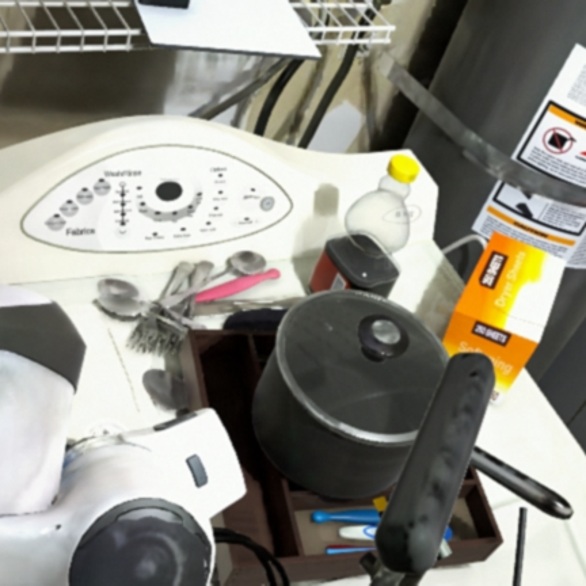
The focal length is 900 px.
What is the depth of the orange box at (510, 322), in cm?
109.6
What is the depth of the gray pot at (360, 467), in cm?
93.8
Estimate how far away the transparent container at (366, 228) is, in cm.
110.1
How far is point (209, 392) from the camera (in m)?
1.03
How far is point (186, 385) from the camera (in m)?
1.02
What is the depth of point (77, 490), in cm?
46.6
